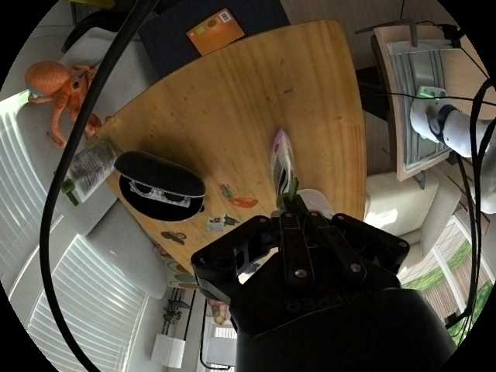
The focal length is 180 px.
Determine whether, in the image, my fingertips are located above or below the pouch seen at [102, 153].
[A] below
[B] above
[A]
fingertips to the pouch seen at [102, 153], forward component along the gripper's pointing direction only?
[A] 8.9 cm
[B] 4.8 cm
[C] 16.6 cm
[A]
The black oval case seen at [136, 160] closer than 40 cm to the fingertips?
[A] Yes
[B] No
[A]
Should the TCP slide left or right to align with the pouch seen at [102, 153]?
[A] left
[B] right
[A]
